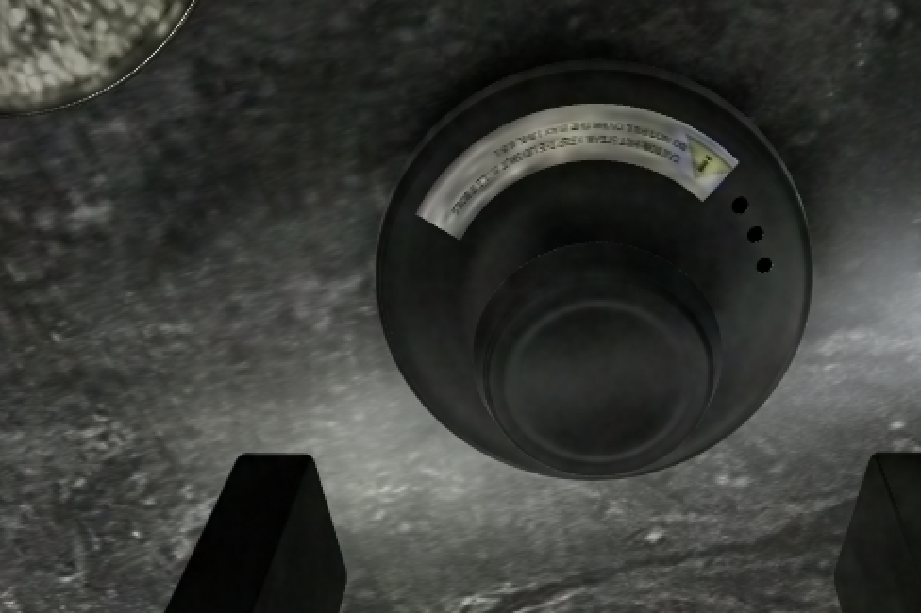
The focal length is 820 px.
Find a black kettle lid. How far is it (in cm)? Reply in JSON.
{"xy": [619, 231], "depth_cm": 13.9}
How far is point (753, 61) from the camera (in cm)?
14.6
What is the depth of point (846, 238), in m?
0.16
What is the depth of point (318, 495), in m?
0.08
